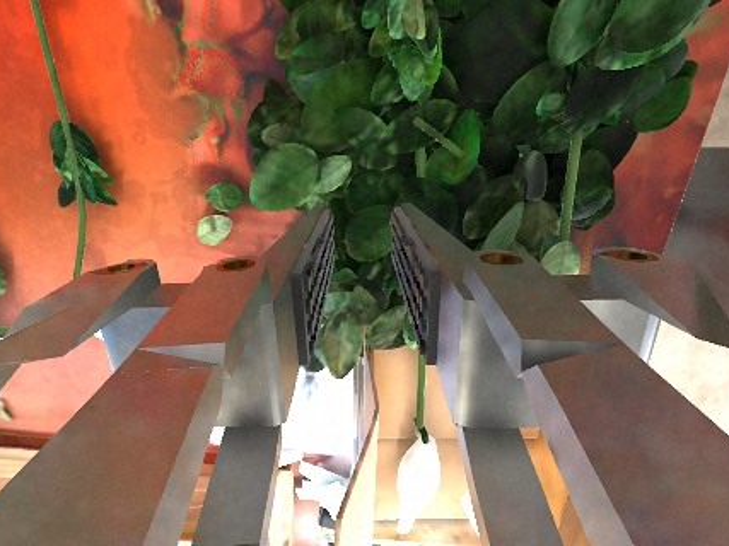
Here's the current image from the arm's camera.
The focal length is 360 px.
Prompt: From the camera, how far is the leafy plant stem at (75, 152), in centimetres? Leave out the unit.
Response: 28.2

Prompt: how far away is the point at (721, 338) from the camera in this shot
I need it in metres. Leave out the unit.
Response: 0.036

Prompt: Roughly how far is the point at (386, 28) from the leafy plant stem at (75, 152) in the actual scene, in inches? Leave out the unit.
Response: 10.5

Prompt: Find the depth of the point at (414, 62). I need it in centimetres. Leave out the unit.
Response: 20.1

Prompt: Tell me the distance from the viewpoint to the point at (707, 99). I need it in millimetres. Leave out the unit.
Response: 306

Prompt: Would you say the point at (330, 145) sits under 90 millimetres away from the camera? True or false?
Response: false

